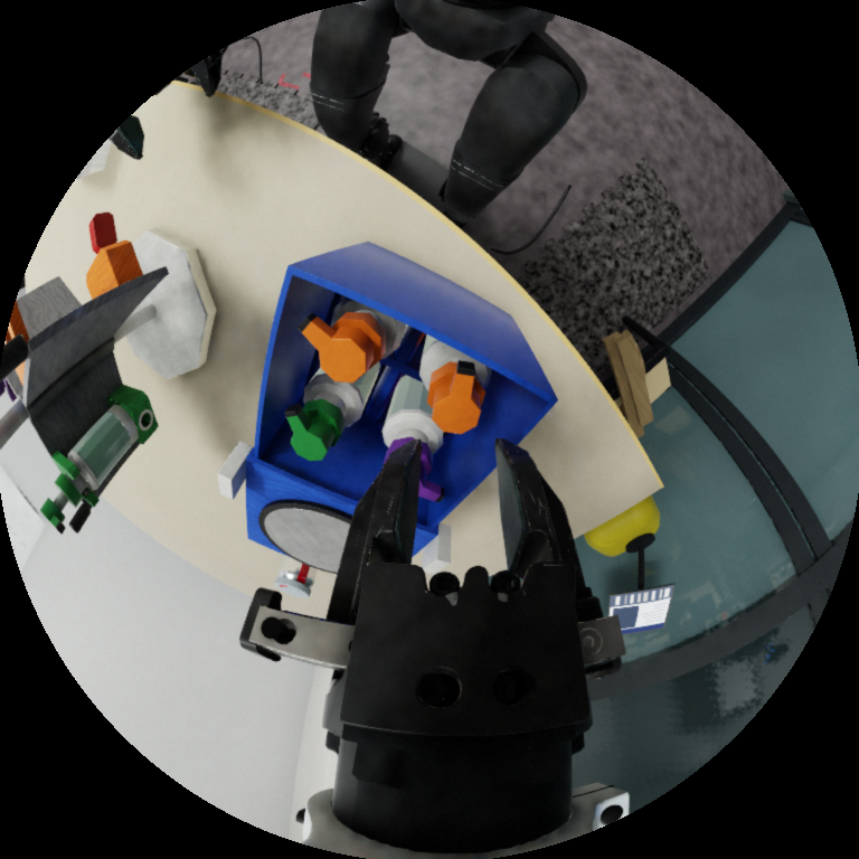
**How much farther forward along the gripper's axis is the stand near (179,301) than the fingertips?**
The forward offset of the stand near (179,301) from the gripper's fingertips along the tool axis is 11.2 cm.

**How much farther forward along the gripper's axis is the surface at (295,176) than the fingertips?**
The forward offset of the surface at (295,176) from the gripper's fingertips along the tool axis is 12.6 cm.

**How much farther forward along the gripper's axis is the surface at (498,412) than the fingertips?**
The forward offset of the surface at (498,412) from the gripper's fingertips along the tool axis is 4.3 cm.

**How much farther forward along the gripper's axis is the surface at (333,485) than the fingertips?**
The forward offset of the surface at (333,485) from the gripper's fingertips along the tool axis is 2.1 cm.

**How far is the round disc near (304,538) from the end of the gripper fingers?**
Distance from the claw tips to the round disc near (304,538) is estimated at 14.5 cm.

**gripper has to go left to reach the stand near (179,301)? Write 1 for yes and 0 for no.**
1

